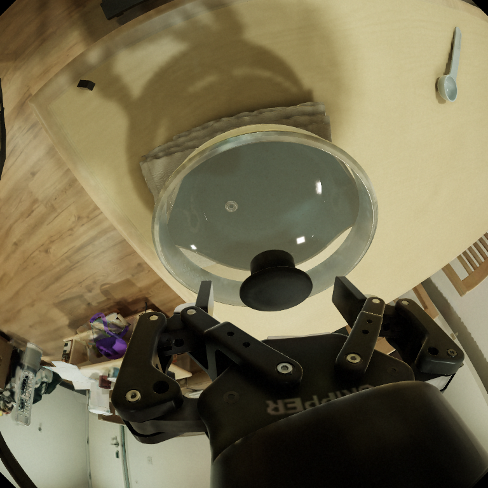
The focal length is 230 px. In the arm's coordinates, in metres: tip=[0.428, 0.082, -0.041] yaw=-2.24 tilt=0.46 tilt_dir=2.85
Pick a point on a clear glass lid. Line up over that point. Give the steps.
Clear glass lid: at (287, 245)
Where the gripper would land: (265, 263)
Error right in the image ~ 0.016 m
Error up in the image ~ 0.019 m
Image right, in the arm's axes = (cos(yaw), sin(yaw)) = (cos(-2.24), sin(-2.24)) = (-0.620, -0.784)
Image up, in the arm's axes = (-sin(yaw), cos(yaw)) = (0.784, -0.620)
Move = error right * image right + error up * image up = 0.016 * (-0.620, -0.784) + 0.019 * (0.784, -0.620) = (0.005, -0.024) m
Goal = tip + move = (0.428, 0.082) + (0.005, -0.024) = (0.433, 0.058) m
Length of the move = sqrt(0.005**2 + (-0.024)**2) = 0.025 m
Lined up before moving (within 0.02 m)? 0.025 >= 0.02, so no
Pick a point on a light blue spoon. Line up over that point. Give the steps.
Light blue spoon: at (449, 87)
Where the gripper would land: (265, 263)
Error right in the image ~ 0.320 m
Error up in the image ~ 0.197 m
Image right, in the arm's axes = (cos(yaw), sin(yaw)) = (cos(-2.24), sin(-2.24)) = (-0.620, -0.784)
Image up, in the arm's axes = (-sin(yaw), cos(yaw)) = (0.784, -0.620)
Move = error right * image right + error up * image up = 0.320 * (-0.620, -0.784) + 0.197 * (0.784, -0.620) = (-0.044, -0.373) m
Goal = tip + move = (0.428, 0.082) + (-0.044, -0.373) = (0.384, -0.291) m
Length of the move = sqrt((-0.044)**2 + (-0.373)**2) = 0.376 m
Lined up before moving (within 0.02 m)? 0.376 >= 0.02, so no
